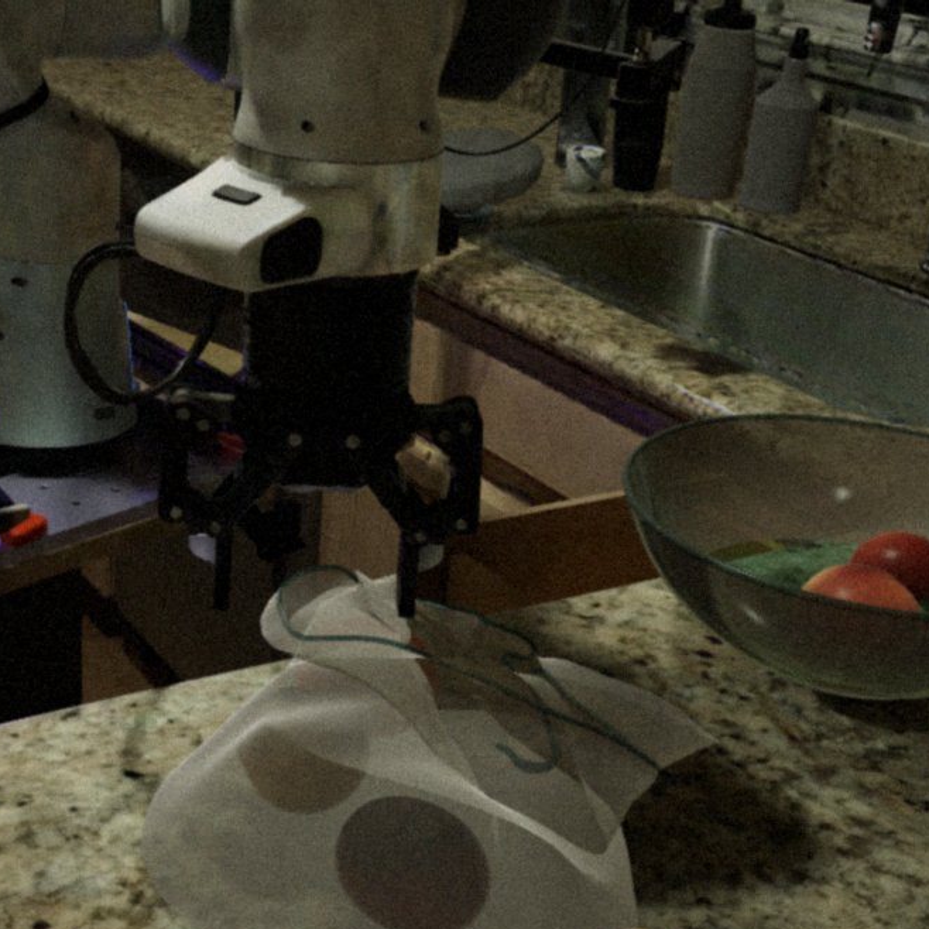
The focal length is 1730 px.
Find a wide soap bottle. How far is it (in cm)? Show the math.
Position in the image: (722, 93)
Edges: (682, 93), (750, 104)
Span in pixels = sqrt((750 - 682)^2 + (104 - 93)^2) = 69 px
Real span: about 8.5 cm
Depth = focal length * real span / span in pixels = 1730 * 8.5 / 69 = 213.1 cm
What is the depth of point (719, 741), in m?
0.935
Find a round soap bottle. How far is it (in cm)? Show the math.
Position in the image: (782, 133)
Edges: (765, 212), (802, 28)
Span in pixels = sqrt((802 - 765)^2 + (212 - 28)^2) = 188 px
Real span: about 21.7 cm
Depth = focal length * real span / span in pixels = 1730 * 21.7 / 188 = 199.7 cm
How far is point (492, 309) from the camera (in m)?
1.705
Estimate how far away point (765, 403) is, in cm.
145.7
